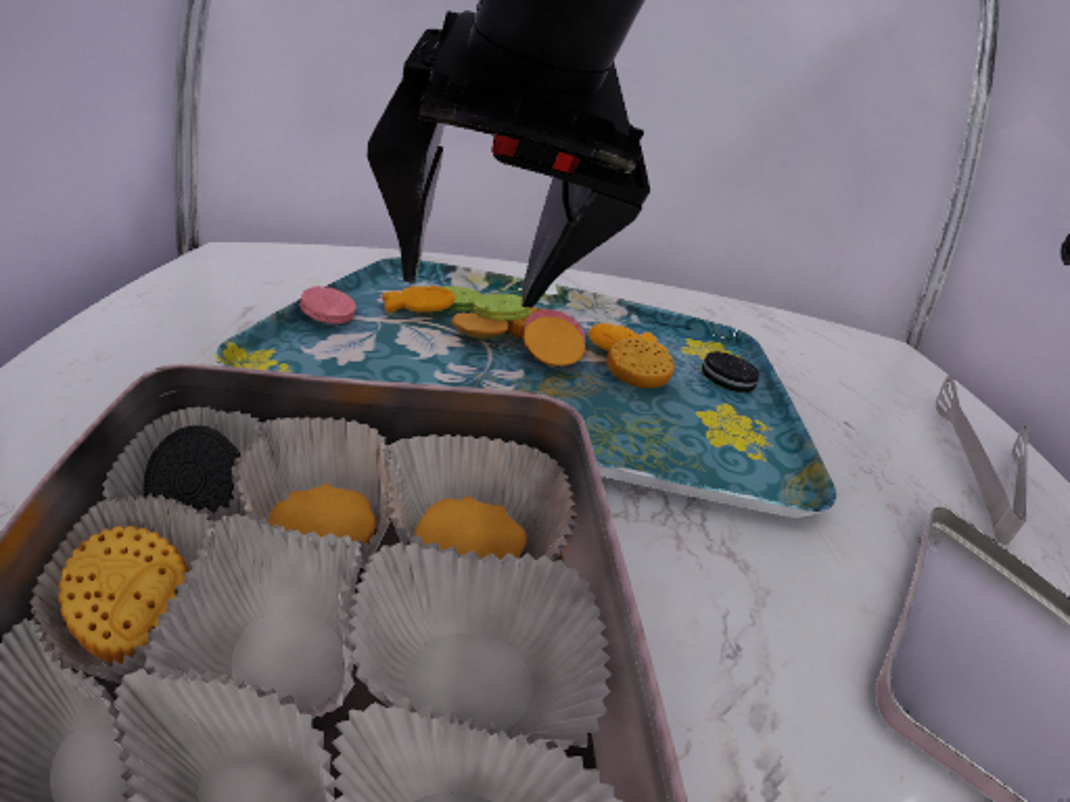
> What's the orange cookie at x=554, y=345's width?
4.3 centimetres
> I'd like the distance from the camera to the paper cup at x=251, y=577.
13.7 centimetres
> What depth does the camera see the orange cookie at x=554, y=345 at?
32.5 centimetres
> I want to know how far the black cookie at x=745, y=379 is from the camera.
33.5 centimetres
